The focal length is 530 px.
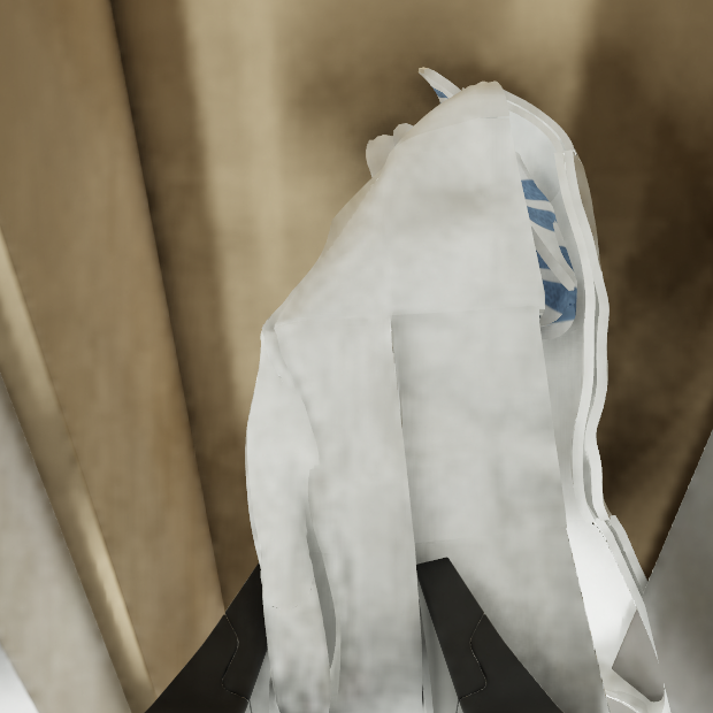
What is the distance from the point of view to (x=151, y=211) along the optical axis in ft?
0.75

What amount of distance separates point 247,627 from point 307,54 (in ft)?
0.66

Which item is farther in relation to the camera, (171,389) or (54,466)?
(171,389)

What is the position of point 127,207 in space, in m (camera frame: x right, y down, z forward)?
(-0.083, -0.054, 0.192)

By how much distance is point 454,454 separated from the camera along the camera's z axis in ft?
0.40

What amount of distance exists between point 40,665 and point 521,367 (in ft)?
0.45

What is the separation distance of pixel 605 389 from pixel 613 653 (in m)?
0.08

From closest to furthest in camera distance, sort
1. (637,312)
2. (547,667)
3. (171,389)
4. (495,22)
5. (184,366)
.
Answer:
1. (547,667)
2. (495,22)
3. (171,389)
4. (184,366)
5. (637,312)

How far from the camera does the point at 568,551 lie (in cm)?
12.2

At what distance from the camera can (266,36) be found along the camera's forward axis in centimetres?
20.3

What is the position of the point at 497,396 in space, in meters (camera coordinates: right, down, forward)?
(0.034, 0.010, 0.127)

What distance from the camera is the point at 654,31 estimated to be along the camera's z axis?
0.733 feet

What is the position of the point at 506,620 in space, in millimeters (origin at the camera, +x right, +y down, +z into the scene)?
(33, 58, 116)

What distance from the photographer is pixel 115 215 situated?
0.18 metres

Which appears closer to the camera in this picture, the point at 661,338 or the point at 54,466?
the point at 54,466

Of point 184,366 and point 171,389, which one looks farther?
point 184,366

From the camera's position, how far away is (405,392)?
0.12 meters

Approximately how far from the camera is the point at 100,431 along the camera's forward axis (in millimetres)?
148

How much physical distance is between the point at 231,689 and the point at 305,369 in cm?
6.0

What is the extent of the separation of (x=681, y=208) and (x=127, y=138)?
0.26 metres

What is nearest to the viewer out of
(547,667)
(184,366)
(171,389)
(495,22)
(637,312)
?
(547,667)

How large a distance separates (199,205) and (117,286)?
0.231ft

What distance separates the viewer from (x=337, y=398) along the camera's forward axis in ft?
0.37
